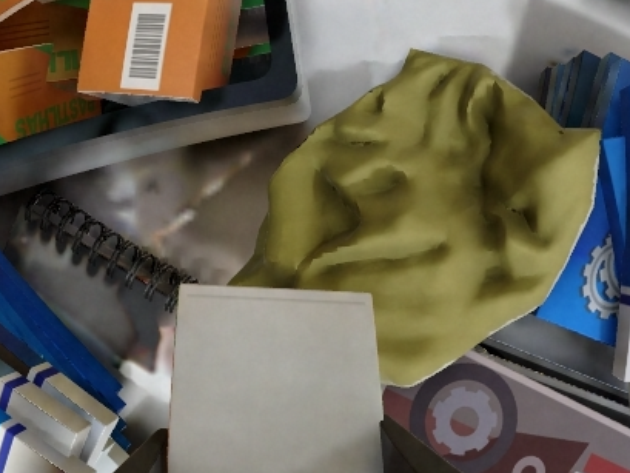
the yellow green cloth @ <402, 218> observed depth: 0.200 metres
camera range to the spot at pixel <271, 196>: 0.226 metres
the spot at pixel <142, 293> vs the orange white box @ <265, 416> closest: The orange white box @ <265, 416>
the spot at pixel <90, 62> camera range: 0.171 metres
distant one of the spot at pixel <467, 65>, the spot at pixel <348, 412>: The spot at pixel <467, 65>
